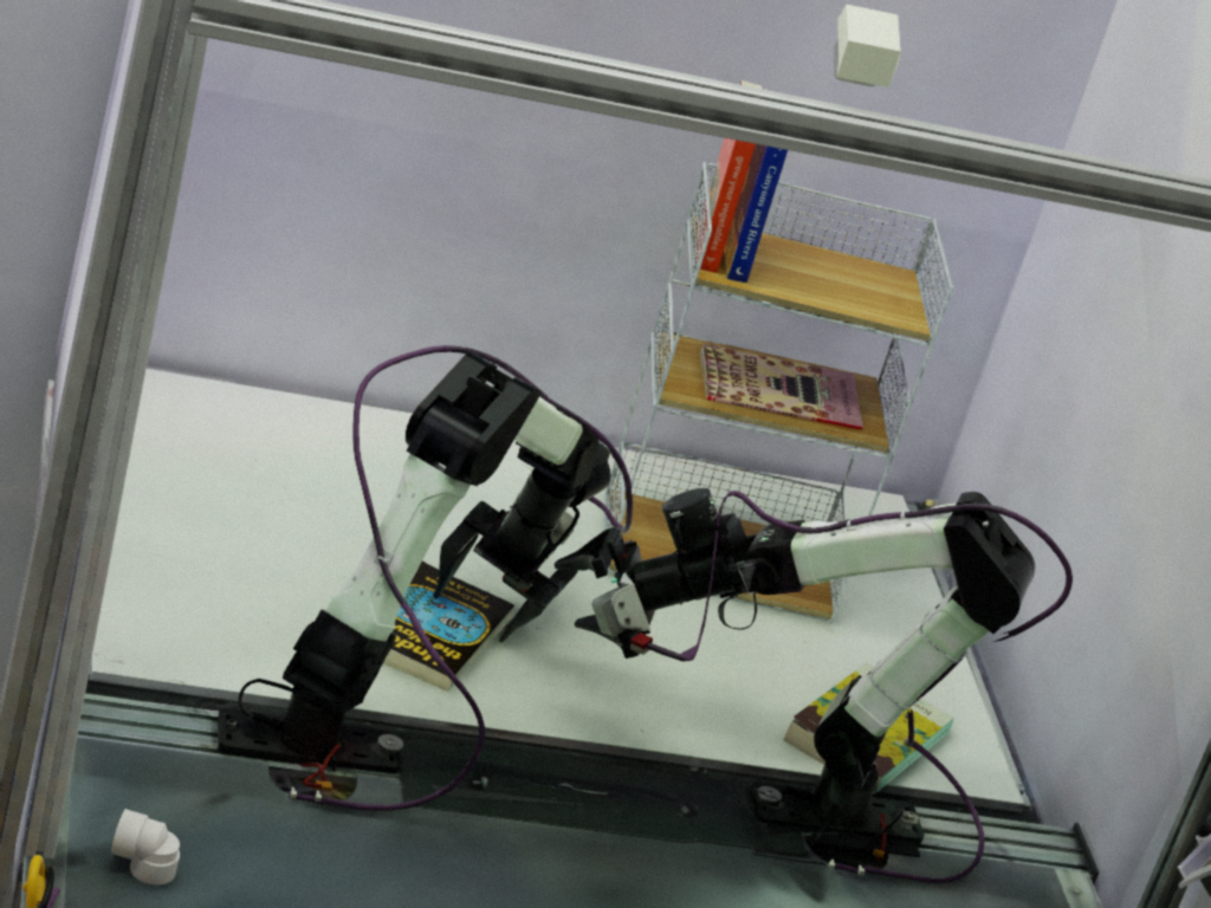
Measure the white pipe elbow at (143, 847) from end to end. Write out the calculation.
Actual size ≈ 7.0 cm
Opposite edges: (113, 838), (178, 859)
Apparent size = √((178 - 113)² + (859 - 838)²) = 68 px
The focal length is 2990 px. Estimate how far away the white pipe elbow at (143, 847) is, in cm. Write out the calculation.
Distance = focal length · actual size / apparent size = 2990 · 7.0 / 68 = 307.8 cm
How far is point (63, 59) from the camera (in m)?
3.661
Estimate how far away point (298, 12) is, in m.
2.542
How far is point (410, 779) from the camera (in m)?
3.251
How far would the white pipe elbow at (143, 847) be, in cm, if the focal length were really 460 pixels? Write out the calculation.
Distance = focal length · actual size / apparent size = 460 · 7.0 / 68 = 47.4 cm
